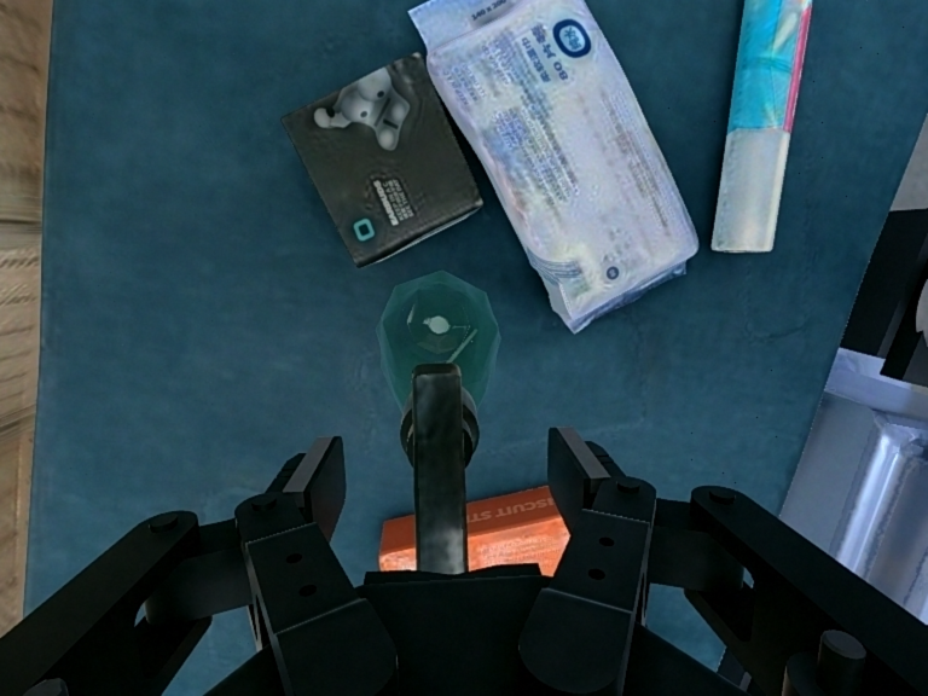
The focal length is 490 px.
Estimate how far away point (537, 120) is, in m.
0.327
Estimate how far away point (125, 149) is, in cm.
39.1
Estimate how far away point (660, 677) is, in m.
0.064
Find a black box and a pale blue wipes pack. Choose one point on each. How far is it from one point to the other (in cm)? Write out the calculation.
Black box: at (352, 146), depth ≈ 32.5 cm
Pale blue wipes pack: at (593, 184), depth ≈ 33.6 cm
Offset across the image ≈ 16.4 cm
Depth offset = 33.6 − 32.5 = 1.1 cm
Total distance = √(offset across the image² + depth offset²) = √(16.4² + 1.1²) = 16.4 cm
